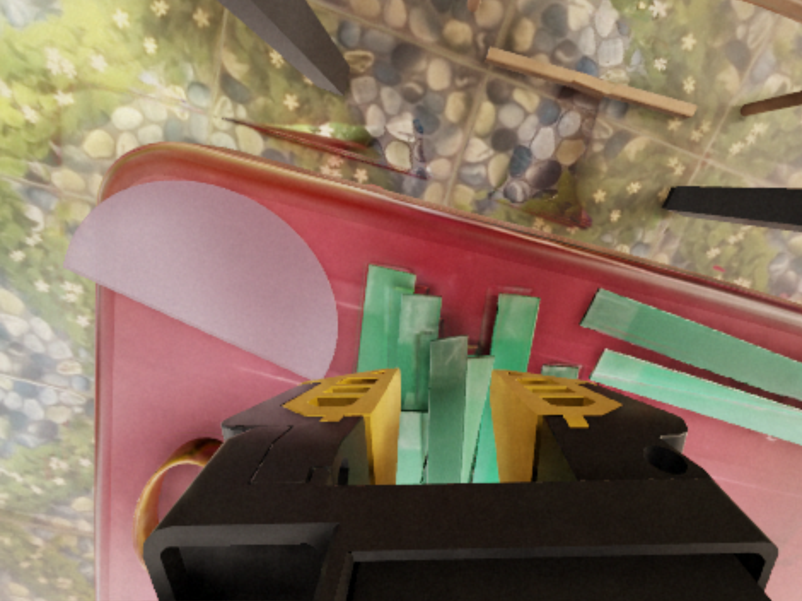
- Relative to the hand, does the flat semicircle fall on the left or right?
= left
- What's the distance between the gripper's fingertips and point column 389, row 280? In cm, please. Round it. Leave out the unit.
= 4
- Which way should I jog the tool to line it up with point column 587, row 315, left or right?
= right
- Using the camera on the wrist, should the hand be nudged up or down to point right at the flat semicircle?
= up
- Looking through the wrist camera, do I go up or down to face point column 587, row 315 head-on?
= up
